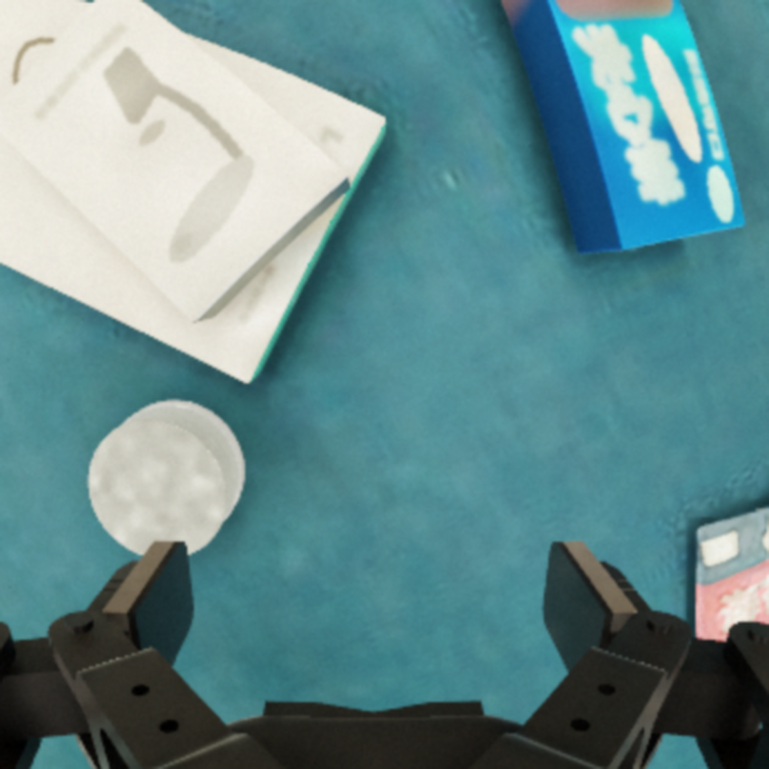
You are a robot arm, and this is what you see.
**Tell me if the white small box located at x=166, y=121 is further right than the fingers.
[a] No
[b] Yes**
a

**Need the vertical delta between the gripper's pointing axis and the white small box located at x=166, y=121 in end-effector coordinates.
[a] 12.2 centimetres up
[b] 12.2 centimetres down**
a

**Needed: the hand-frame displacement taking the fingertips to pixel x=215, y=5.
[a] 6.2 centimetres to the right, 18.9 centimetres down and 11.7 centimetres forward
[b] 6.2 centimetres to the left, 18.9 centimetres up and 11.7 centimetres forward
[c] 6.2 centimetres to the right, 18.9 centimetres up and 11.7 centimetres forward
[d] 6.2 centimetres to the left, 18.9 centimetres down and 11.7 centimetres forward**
b

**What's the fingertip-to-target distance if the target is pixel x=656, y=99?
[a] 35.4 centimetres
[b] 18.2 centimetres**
b

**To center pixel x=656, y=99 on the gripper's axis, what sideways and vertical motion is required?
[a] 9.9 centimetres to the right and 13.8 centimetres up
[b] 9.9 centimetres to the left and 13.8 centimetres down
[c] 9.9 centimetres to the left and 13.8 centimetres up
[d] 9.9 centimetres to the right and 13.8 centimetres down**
a

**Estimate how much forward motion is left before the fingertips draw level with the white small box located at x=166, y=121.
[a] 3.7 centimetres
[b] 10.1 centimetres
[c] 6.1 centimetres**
c

